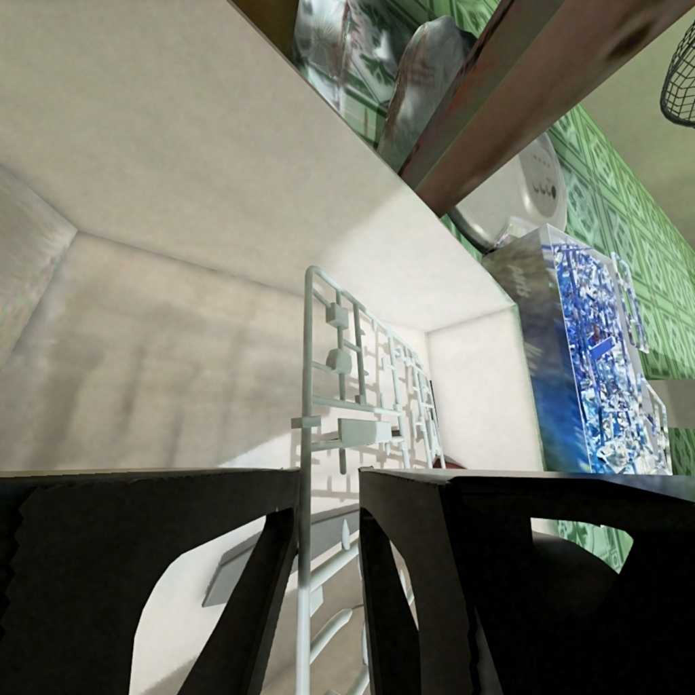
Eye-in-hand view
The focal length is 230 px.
The z-distance from the camera to the white parts runner at pixel column 307, row 586 is 5.6 cm.
Along the viewing axis, point column 99, row 434 lies beyond point column 205, row 670 by 3.8 cm.
The camera is separated from point column 233, row 215 by 8.0 cm.
The camera sees point column 60, row 277 at a depth of 7.3 cm.
The depth at point column 508, row 241 is 31.4 cm.
